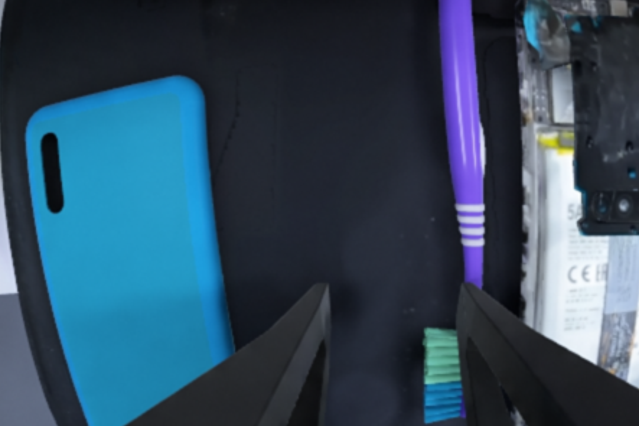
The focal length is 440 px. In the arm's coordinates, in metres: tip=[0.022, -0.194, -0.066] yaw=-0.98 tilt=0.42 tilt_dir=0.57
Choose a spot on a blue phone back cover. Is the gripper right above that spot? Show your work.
Blue phone back cover: pixel (139, 217)
Where the gripper would land: (391, 286)
Error right in the picture ≈ -0.077 m
Error up in the picture ≈ 0.023 m
Picture right, in the arm's axes = (cos(yaw), sin(yaw)) = (cos(-0.98), sin(-0.98)) = (0.557, -0.830)
Picture up, in the arm's axes = (-sin(yaw), cos(yaw)) = (0.830, 0.557)
Move = error right × picture right + error up × picture up = -0.077 × (0.557, -0.830) + 0.023 × (0.830, 0.557) = (-0.024, 0.077) m
Target = tip + move = (0.022, -0.194) + (-0.024, 0.077) = (-0.002, -0.117) m
Length of the move = √((-0.024)² + 0.077²) = 0.081 m
Lined up (within 0.02 m)? 0.081 ≥ 0.02, so no
